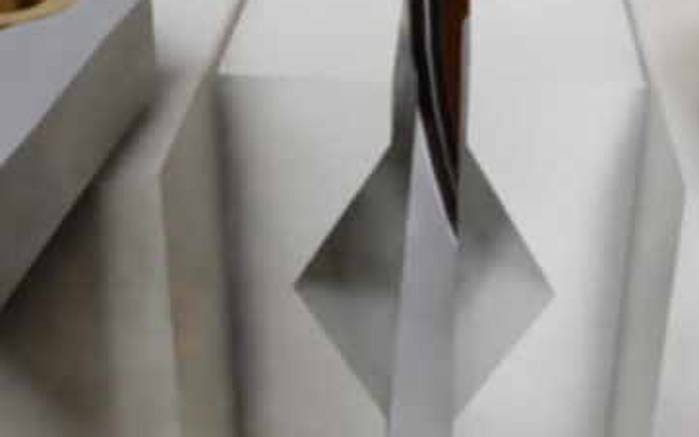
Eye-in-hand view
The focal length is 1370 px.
The camera depth at the spot at (558, 167) is 6.0 cm.
Measured from the camera, the spot at (467, 281) is 7.7 cm away.
The camera is separated from the spot at (552, 316) by 6.4 cm.
The vector from the spot at (552, 316) to the spot at (521, 405) has a length of 0.5 cm.
By my estimate, the spot at (521, 405) is 6.6 cm from the camera.
